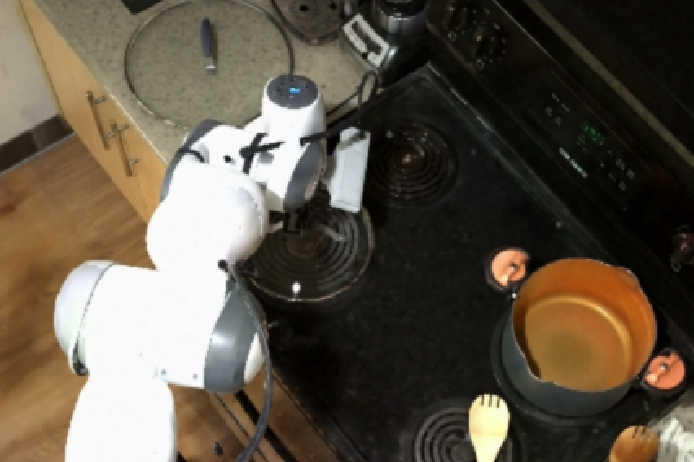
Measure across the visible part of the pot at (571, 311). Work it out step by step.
Actual span: about 24.3 cm
Edge pixels: (569, 259), (606, 409)
Apparent span = sqrt((606 - 569)^2 + (409 - 259)^2) = 154 px
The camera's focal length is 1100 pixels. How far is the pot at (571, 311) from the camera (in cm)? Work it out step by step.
Depth = focal length * actual span / apparent span = 1100 * 24.3 / 154 = 173.6 cm
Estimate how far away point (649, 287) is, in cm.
183.3
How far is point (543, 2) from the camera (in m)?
1.100
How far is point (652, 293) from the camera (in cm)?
183.5
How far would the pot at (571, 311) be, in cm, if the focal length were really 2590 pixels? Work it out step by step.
Depth = focal length * actual span / apparent span = 2590 * 24.3 / 154 = 408.7 cm
